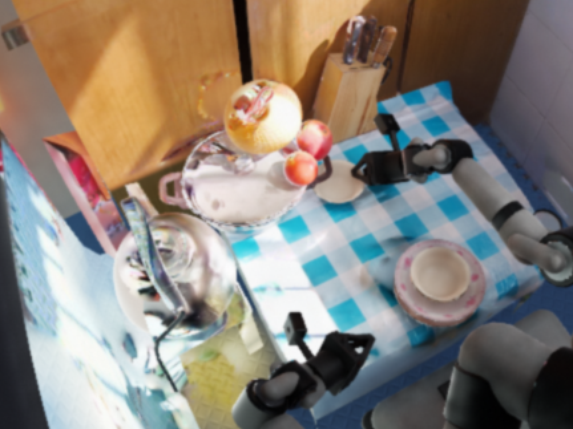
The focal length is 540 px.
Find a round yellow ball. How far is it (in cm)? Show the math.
Position in the image: (269, 116)
Endpoints: (224, 116), (301, 116)
Span in the image = 301 − 224 = 77 px
Real span ≈ 14.9 cm
Depth = focal length × real span ÷ span in the image = 540 × 14.9 ÷ 77 = 104.5 cm
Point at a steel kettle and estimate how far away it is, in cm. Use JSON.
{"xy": [176, 290], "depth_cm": 88.8}
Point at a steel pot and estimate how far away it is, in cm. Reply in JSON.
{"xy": [180, 187], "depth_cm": 106.6}
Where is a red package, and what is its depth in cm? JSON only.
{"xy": [105, 231], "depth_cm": 119.4}
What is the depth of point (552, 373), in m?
0.480
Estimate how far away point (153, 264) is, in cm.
83.8
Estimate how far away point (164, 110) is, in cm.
100.3
